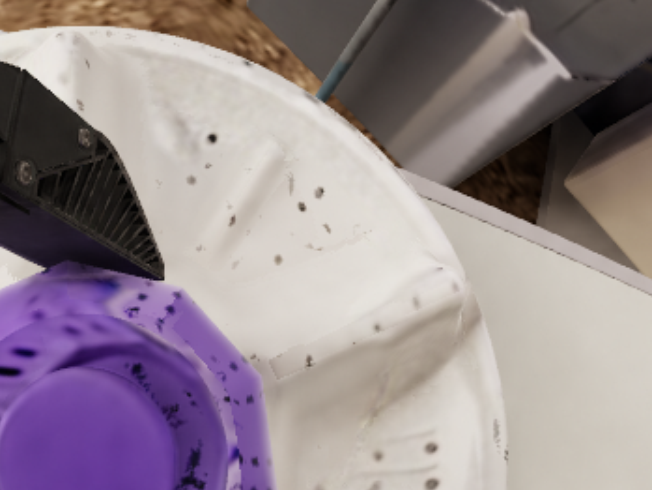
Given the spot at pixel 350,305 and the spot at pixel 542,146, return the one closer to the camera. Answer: spot at pixel 350,305
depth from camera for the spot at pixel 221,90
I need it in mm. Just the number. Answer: 269
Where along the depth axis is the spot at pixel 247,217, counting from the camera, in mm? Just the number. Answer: 253
